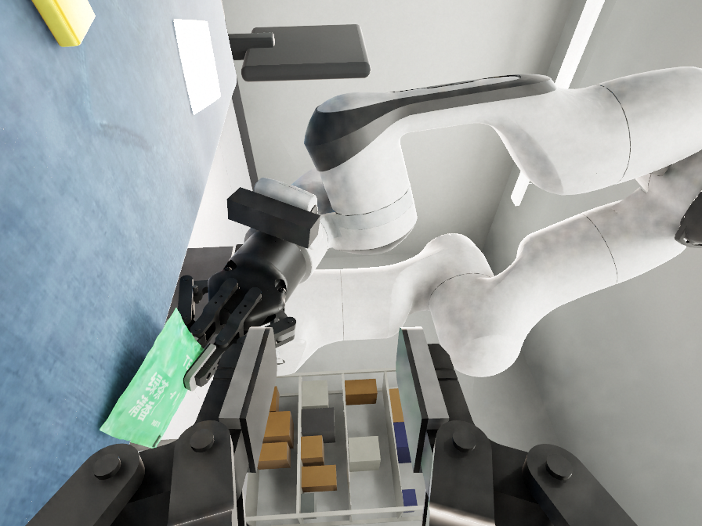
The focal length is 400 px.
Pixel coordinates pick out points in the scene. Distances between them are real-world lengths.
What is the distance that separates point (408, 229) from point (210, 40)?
0.368 metres

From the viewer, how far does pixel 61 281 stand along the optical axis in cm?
21.2

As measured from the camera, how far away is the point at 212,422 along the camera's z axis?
91mm

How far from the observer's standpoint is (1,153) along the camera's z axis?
7.02 inches

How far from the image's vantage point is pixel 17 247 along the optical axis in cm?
18.4

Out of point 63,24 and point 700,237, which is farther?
point 700,237

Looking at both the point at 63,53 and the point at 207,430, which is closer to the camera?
the point at 207,430

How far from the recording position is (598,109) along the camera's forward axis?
1.302 ft

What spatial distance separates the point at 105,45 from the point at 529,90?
0.361 metres

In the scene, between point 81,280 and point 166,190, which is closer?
point 81,280

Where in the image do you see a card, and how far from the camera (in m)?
[194,52], 0.461 m

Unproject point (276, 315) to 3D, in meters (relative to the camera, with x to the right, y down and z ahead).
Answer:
(-0.073, 0.052, 0.385)

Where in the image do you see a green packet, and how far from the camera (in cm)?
(168, 369), 28.8 cm

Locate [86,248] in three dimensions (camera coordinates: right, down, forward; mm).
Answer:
(-160, -9, 236)

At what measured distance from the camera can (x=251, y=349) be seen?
4.50 inches

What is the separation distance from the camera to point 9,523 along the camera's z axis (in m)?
0.169

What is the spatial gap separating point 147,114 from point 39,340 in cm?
21.4

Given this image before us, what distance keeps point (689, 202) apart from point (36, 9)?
23.32 inches

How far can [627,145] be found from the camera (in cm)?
39.7
